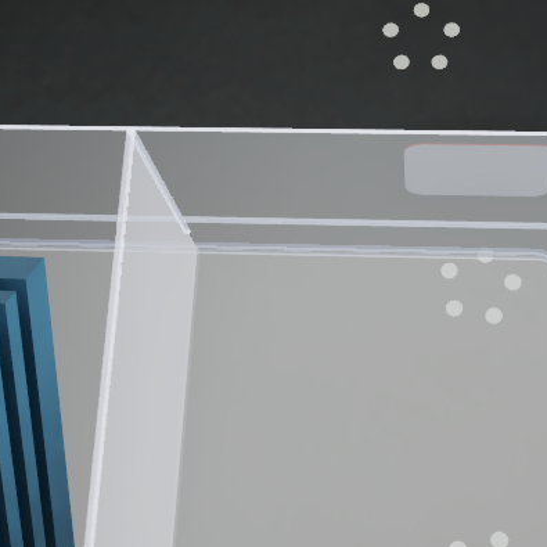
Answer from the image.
| estimated depth of point [133, 49] (metres) | 0.235 |
| estimated 3D distance, point [17, 445] to point [208, 46] (metres) | 0.174 |
| depth reading for point [71, 112] (metres) | 0.232 |
| point [215, 13] distance from lens (metres) | 0.235 |
| nearer the camera, point [490, 74] or point [17, 445] | point [17, 445] |
| depth of point [353, 49] (metres) | 0.229 |
